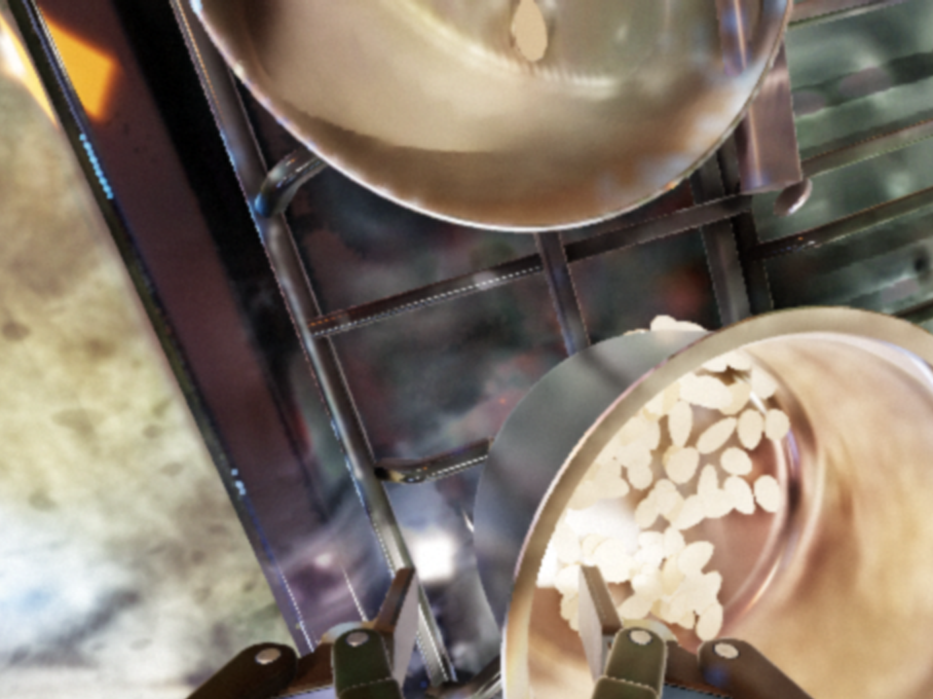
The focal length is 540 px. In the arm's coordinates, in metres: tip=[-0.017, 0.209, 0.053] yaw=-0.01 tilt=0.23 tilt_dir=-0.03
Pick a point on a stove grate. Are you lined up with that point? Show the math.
Stove grate: at (219, 82)
Going straight down, the gripper lands at: (448, 479)
Gap right in the picture ~ -0.095 m
Gap up in the picture ~ 0.182 m
Picture right, in the arm's axes = (cos(yaw), sin(yaw)) = (cos(-0.01), sin(-0.01)) = (1.000, -0.010)
Picture up, in the arm's axes = (-sin(yaw), cos(yaw)) = (0.010, 1.000)
Move = gap right * picture right + gap up * picture up = -0.095 * (1.000, -0.010) + 0.182 * (0.010, 1.000) = (-0.093, 0.183) m
Goal = tip + move = (-0.017, 0.209) + (-0.093, 0.183) = (-0.110, 0.392) m
Distance to move = sqrt((-0.093)**2 + 0.183**2) = 0.205 m
Lined up (within 0.02 m)? 0.205 >= 0.02, so no
